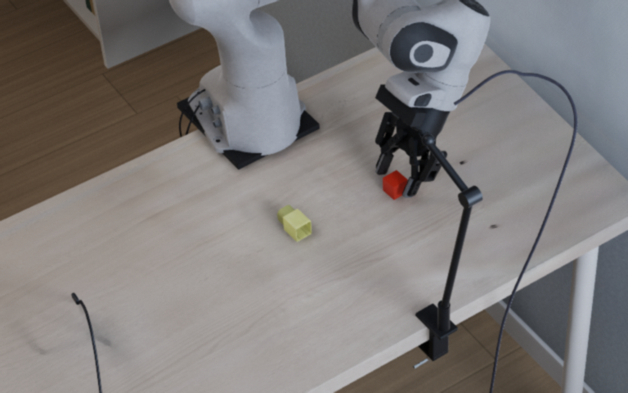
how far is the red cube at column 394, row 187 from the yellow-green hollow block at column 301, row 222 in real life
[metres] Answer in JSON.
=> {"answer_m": 0.17}
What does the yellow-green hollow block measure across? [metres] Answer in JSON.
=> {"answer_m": 0.04}
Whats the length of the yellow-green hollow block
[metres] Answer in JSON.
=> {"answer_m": 0.06}
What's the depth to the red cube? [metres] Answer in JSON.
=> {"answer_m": 2.61}
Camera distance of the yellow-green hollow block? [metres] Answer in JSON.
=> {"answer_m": 2.56}
